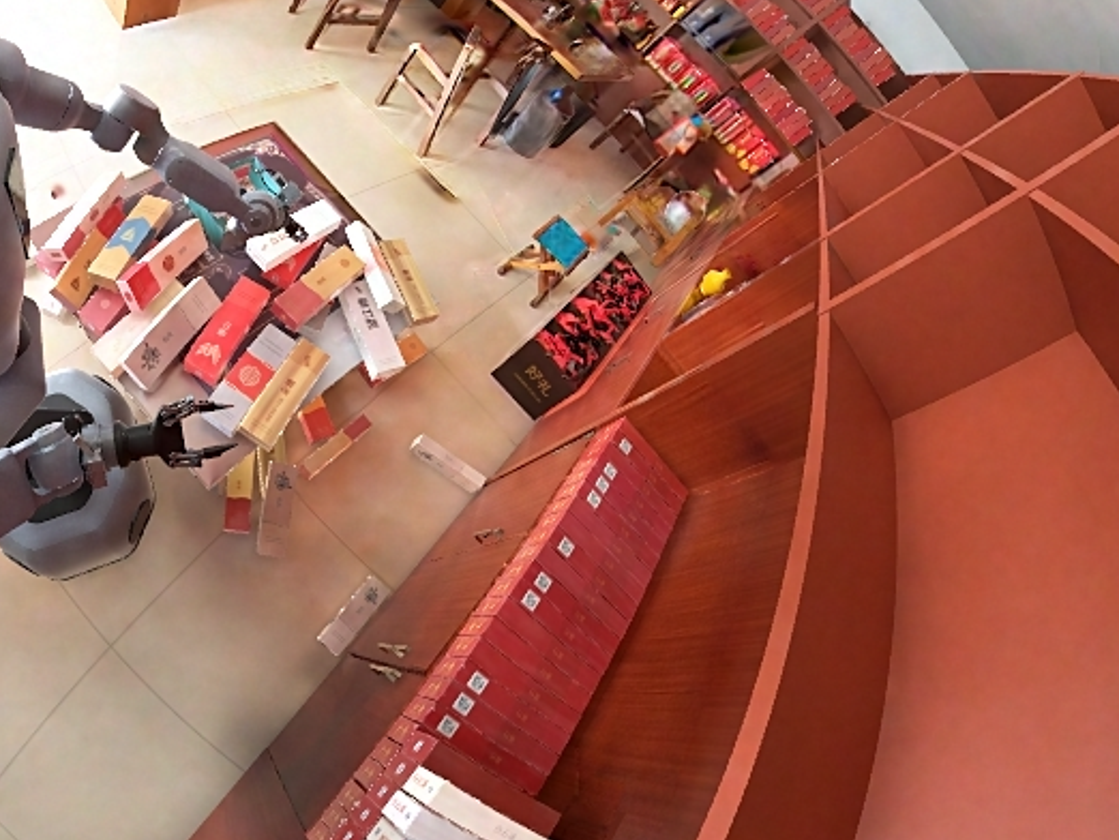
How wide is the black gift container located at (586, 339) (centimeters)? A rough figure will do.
~29 centimeters.

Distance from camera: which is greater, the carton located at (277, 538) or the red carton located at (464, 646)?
The carton.

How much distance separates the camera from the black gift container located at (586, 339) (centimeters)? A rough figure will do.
~204 centimeters.

